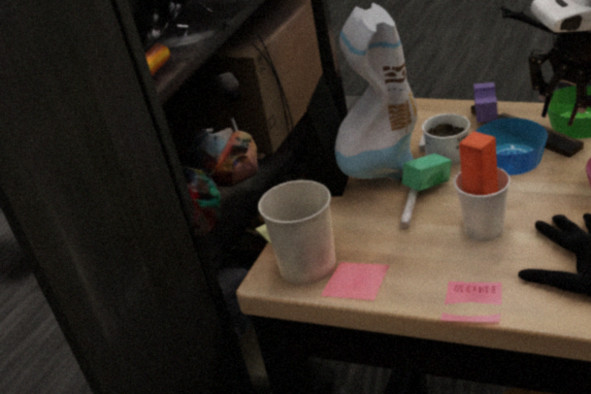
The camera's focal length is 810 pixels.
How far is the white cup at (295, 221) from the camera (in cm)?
114.5
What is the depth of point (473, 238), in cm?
118.1
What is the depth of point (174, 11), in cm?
163.9
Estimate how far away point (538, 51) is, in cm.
123.9
